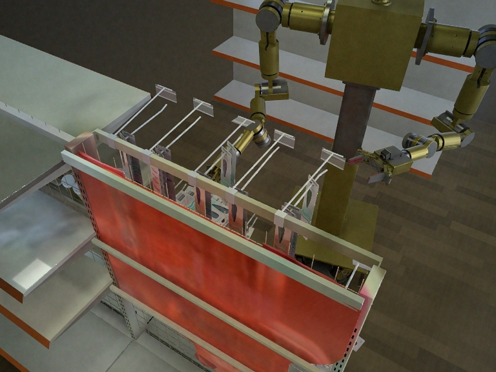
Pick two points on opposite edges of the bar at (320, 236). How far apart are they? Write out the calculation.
Real size ~ 24.4 cm
Endpoints: (284, 220), (380, 264)
Size in pixels = sqrt((380 - 284)**2 + (264 - 220)**2) = 106 px
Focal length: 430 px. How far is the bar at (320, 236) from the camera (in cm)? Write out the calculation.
Distance from the camera = focal length * real size / size in pixels = 430 * 24.4 / 106 = 99.0 cm
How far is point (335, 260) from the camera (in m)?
2.219
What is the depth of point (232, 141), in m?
3.347
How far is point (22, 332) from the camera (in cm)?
204.6
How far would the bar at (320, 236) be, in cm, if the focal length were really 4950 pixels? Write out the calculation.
Distance from the camera = focal length * real size / size in pixels = 4950 * 24.4 / 106 = 1139.4 cm
